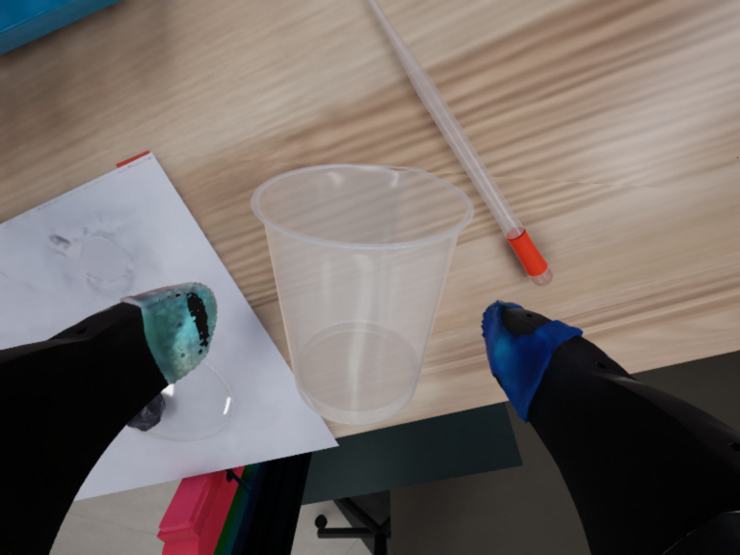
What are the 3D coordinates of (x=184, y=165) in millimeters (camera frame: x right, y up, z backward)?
(-85, 52, -161)

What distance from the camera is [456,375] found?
0.716 ft

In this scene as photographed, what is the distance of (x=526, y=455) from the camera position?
79.2 centimetres

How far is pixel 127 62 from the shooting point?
0.142 metres

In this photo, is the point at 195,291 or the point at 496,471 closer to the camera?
the point at 195,291

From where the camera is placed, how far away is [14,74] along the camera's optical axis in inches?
5.73

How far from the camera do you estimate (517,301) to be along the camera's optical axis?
0.190 m

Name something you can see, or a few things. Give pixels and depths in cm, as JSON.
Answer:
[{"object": "clear cup", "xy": [379, 234], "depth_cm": 17.2}, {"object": "clear dropper", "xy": [433, 97], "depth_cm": 13.7}]

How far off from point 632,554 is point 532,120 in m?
0.143

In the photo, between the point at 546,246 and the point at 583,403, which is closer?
the point at 583,403

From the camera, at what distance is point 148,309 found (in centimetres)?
9.2

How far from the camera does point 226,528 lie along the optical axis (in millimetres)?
273

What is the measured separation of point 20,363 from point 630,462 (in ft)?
0.388

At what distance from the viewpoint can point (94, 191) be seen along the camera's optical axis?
16.6 centimetres

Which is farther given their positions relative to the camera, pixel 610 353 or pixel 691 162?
pixel 610 353

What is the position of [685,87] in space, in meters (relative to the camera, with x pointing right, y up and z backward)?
(0.124, 0.075, -0.138)

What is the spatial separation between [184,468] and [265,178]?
9.67 inches

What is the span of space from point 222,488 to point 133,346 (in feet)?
0.814
